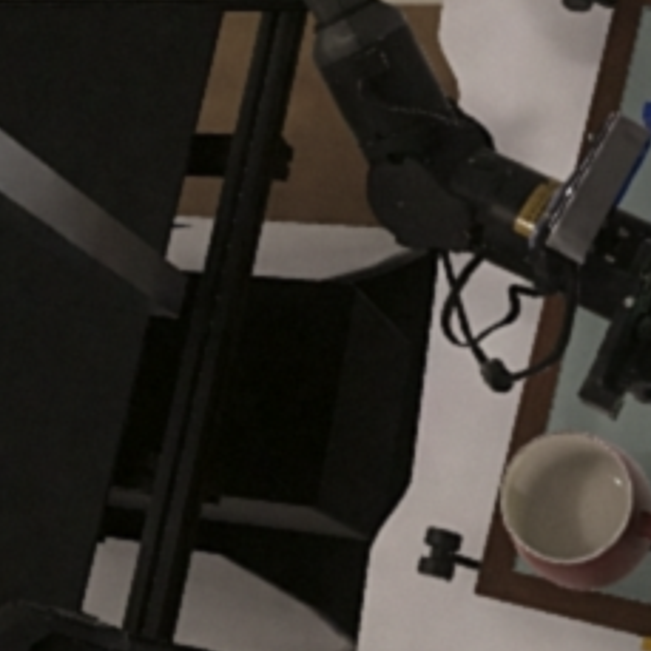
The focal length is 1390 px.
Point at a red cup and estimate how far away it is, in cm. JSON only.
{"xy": [578, 524], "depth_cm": 89.7}
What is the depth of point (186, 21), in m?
1.220
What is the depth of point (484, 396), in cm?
101.6
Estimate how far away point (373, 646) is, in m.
0.968
